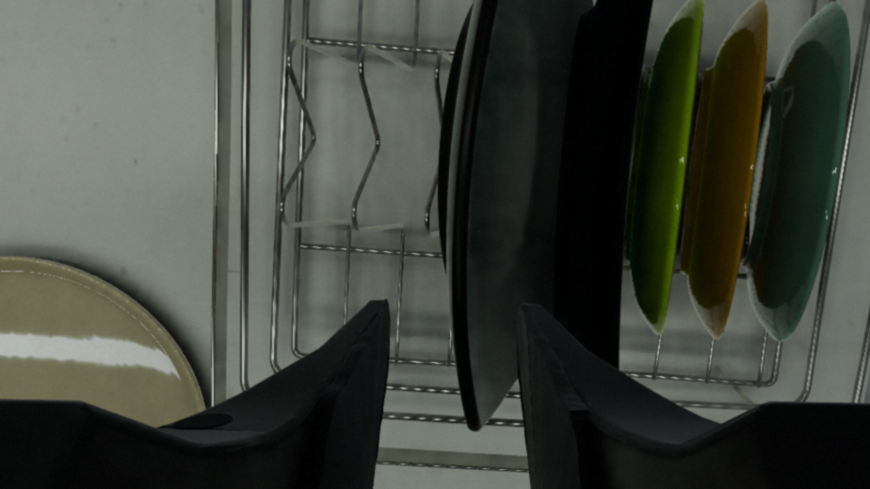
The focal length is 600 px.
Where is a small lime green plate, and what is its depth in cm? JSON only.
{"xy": [652, 198], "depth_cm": 22.1}
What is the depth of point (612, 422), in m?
0.072
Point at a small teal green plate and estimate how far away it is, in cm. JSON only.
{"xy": [801, 118], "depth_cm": 22.7}
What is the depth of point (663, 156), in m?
0.215
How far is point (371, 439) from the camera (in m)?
0.126
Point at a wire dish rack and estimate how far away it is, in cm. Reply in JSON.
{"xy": [346, 248], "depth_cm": 32.9}
